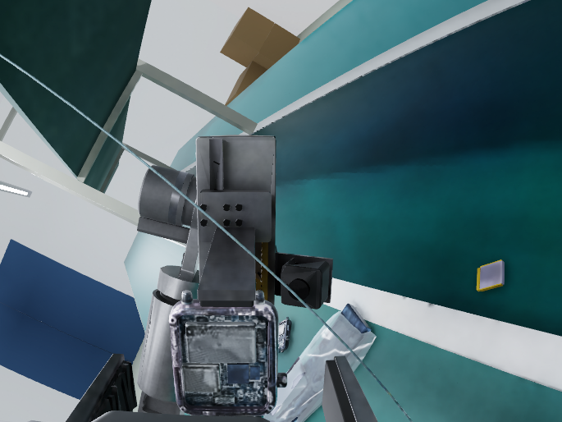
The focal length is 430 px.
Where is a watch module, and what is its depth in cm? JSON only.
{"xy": [217, 378], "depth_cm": 15.6}
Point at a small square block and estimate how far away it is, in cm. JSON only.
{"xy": [485, 275], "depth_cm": 33.7}
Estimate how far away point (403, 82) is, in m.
0.63
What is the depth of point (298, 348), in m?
0.57
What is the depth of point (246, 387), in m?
0.16
